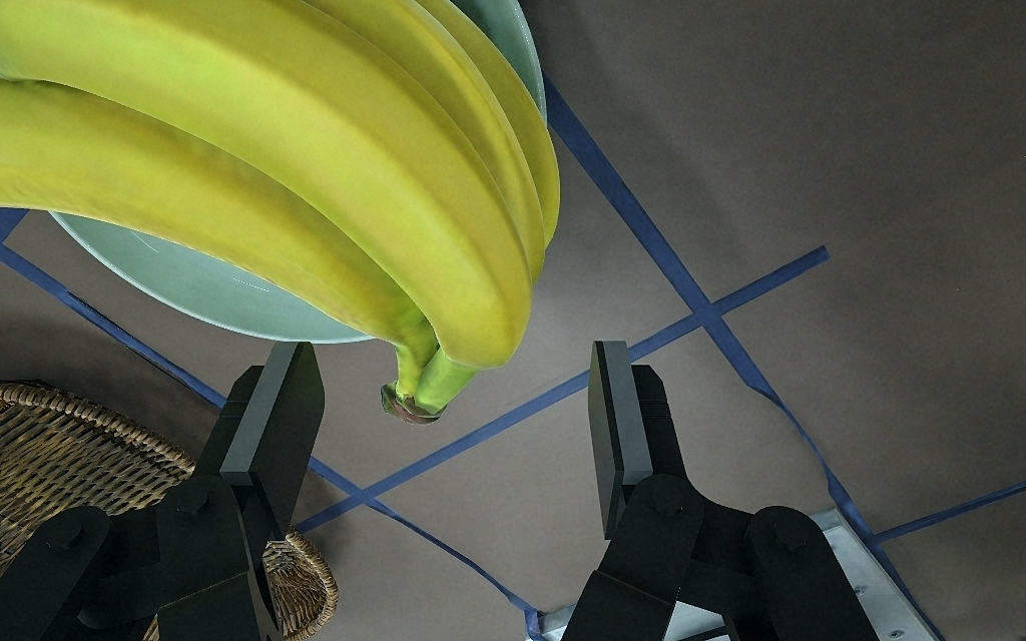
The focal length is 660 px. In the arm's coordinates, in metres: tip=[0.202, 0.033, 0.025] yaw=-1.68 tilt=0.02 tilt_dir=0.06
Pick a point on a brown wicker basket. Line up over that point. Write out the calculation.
Brown wicker basket: at (45, 398)
Going straight down, the gripper lands at: (460, 305)
Gap right in the picture ≈ -0.205 m
Gap up in the picture ≈ -0.119 m
Picture right, in the arm's axes = (cos(yaw), sin(yaw)) = (cos(-1.68), sin(-1.68)) = (-0.109, -0.994)
Picture up, in the arm's axes = (-sin(yaw), cos(yaw)) = (0.994, -0.109)
Move = gap right × picture right + gap up × picture up = -0.205 × (-0.109, -0.994) + (-0.119) × (0.994, -0.109) = (-0.096, 0.217) m
New position = tip + move = (0.202, 0.033) + (-0.096, 0.217) = (0.106, 0.250) m
Distance to move = √((-0.096)² + 0.217²) = 0.237 m
Lined up to begin with (within 0.02 m)? 0.237 ≥ 0.02, so no
